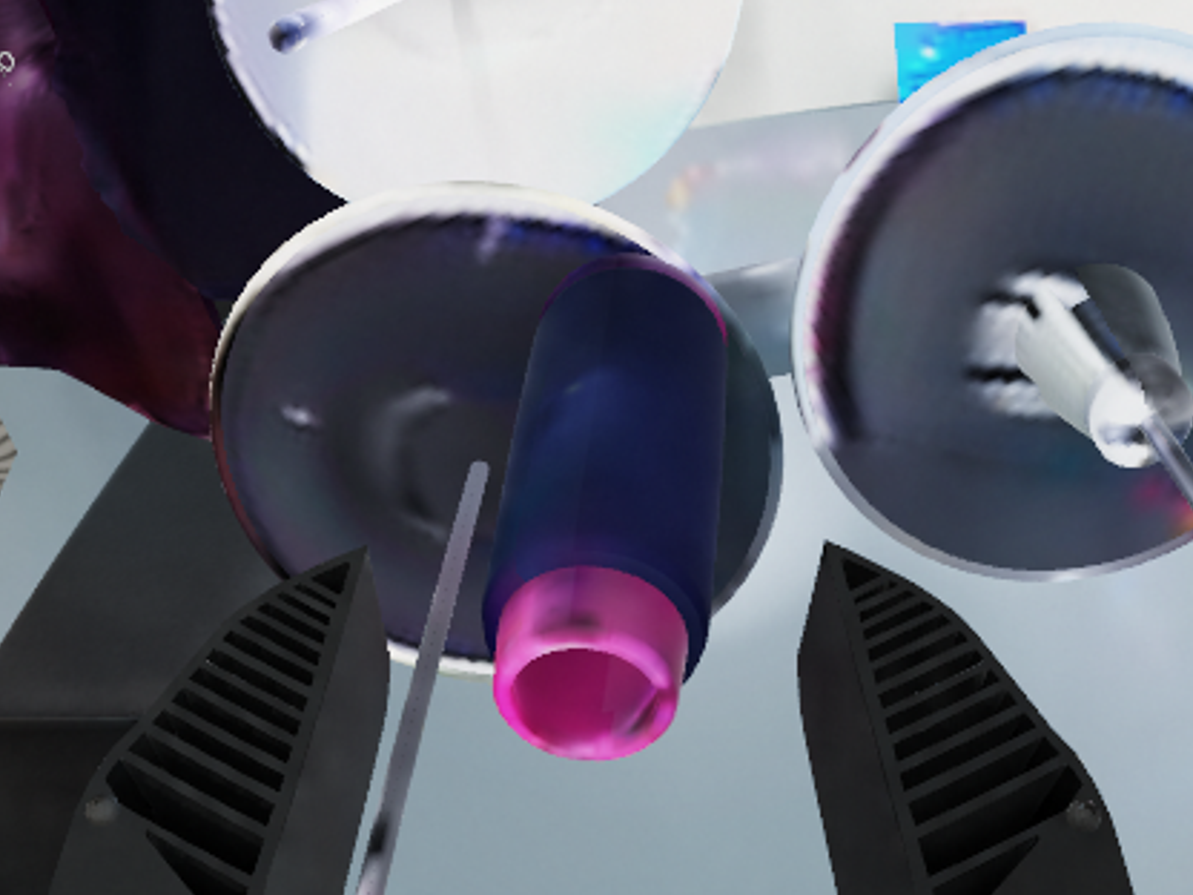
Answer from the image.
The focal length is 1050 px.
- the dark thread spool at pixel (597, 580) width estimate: 3 cm
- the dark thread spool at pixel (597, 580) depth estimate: 13 cm
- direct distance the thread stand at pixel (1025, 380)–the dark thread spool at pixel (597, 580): 13 cm
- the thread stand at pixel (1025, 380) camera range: 21 cm
